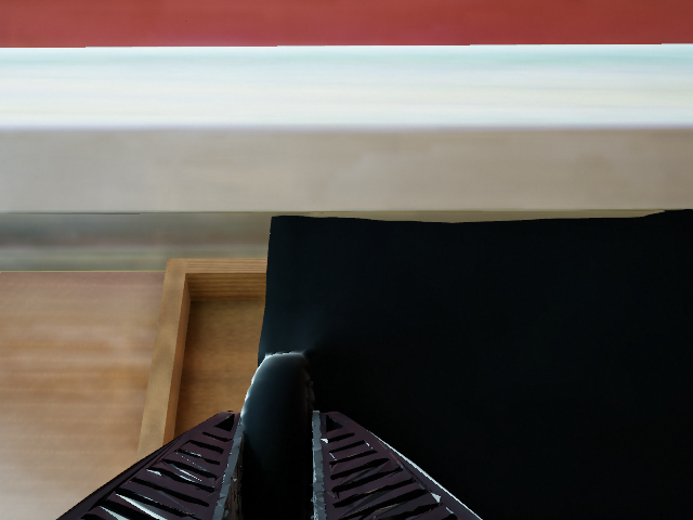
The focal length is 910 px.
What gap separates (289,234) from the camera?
181 mm

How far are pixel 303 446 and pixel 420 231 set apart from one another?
0.056 metres

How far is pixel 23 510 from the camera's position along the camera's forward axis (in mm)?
312

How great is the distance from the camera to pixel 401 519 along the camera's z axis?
0.408 feet

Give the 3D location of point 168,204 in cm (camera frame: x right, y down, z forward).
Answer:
(-7.4, -2.3, 37.7)

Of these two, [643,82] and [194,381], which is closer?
[194,381]

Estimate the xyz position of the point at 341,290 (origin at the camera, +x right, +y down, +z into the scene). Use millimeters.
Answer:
(-1, 6, 174)

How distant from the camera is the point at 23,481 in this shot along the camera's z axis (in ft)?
1.048

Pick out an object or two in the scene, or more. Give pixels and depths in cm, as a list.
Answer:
- wooden tray wall (221, 287): 36.1 cm

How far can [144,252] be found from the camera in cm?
40.5

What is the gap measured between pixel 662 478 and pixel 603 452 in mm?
11

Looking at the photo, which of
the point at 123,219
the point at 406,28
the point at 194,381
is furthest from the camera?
the point at 123,219

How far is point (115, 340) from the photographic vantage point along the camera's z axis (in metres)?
0.362

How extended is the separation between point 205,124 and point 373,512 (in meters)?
0.273

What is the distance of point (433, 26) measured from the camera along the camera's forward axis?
1.188ft

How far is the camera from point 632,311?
0.175 m

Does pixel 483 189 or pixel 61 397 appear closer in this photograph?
pixel 61 397

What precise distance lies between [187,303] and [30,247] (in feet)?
0.298
